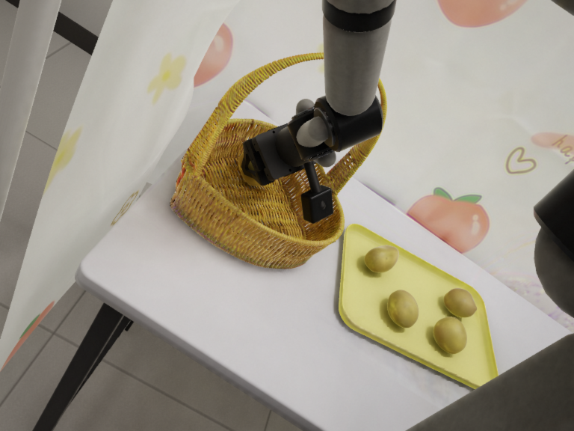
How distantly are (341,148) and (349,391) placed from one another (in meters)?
0.323

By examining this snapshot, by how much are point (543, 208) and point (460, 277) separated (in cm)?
75.6

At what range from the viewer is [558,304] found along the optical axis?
0.295 metres

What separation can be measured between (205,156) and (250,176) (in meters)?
0.140

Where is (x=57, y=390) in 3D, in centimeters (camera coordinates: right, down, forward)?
(-37.0, 28.1, 86.9)

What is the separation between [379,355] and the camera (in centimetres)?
77.3

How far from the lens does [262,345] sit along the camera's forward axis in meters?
0.678

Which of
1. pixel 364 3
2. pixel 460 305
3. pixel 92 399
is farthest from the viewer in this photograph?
pixel 92 399

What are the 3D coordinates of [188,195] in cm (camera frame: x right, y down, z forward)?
(-13.0, -2.6, 71.1)

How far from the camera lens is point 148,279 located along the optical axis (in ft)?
2.143

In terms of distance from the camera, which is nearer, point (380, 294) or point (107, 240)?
point (107, 240)

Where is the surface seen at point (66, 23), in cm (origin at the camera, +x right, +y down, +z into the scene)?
(-82.5, -71.8, 201.9)

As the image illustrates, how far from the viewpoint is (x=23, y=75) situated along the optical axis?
390mm

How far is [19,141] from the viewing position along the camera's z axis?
439 mm

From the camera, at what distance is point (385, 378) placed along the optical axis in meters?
0.749

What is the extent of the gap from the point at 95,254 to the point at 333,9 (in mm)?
392

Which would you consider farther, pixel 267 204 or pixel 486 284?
pixel 486 284

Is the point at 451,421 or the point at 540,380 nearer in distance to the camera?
the point at 540,380

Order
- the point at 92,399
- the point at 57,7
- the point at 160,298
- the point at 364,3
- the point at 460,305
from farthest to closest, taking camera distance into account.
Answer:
the point at 92,399 > the point at 460,305 > the point at 160,298 > the point at 364,3 > the point at 57,7

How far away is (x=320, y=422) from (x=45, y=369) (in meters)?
0.864

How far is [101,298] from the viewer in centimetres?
62.9

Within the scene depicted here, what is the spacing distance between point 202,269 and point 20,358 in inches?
30.78

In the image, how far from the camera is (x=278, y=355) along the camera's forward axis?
2.233ft
